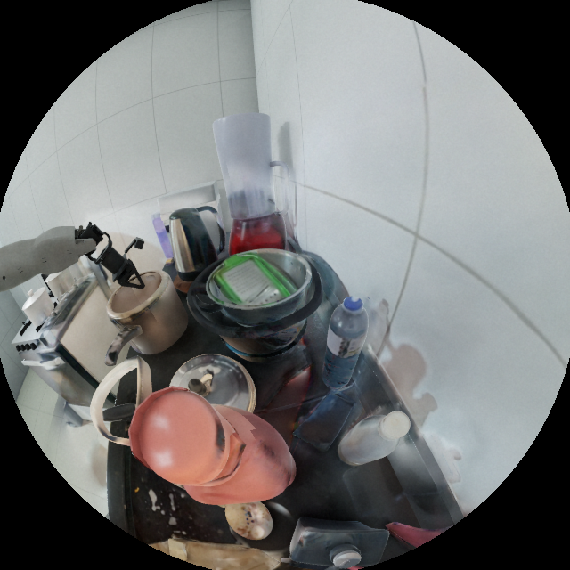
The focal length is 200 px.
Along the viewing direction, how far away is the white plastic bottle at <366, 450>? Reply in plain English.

Estimated at 6.7 inches.

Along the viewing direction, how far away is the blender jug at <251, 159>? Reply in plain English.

Estimated at 19.3 inches.

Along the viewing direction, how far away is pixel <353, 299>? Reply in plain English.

Estimated at 10.8 inches.

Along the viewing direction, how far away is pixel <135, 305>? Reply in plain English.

Estimated at 20.1 inches.

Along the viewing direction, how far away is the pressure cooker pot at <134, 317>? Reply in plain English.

Estimated at 13.9 inches.

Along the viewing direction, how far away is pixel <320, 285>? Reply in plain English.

Estimated at 15.2 inches.

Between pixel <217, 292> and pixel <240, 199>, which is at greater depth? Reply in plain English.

Pixel <240, 199> sits farther back.

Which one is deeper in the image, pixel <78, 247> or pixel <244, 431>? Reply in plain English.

Pixel <78, 247> lies farther out.

